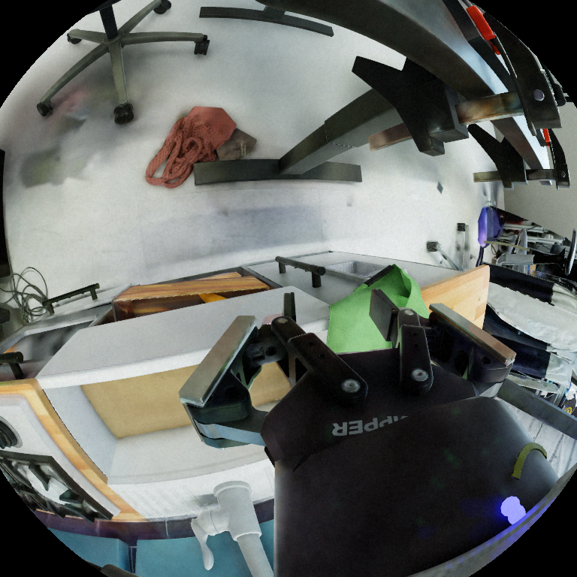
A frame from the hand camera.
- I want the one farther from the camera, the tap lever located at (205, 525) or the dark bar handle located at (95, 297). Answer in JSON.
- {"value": "dark bar handle"}
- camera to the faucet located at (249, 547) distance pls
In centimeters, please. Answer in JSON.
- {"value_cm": 13.4}
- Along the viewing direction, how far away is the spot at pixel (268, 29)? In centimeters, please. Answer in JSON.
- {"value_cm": 54.5}
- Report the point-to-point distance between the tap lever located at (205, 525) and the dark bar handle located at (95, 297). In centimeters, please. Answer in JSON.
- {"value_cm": 54.6}
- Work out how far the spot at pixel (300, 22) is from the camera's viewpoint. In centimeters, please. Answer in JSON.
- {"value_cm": 54.9}
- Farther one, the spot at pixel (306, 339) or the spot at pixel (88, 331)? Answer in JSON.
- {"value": "spot at pixel (88, 331)"}
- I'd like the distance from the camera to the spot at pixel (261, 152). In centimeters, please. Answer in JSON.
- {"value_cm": 68.6}
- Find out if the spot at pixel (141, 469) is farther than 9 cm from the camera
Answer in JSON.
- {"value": true}
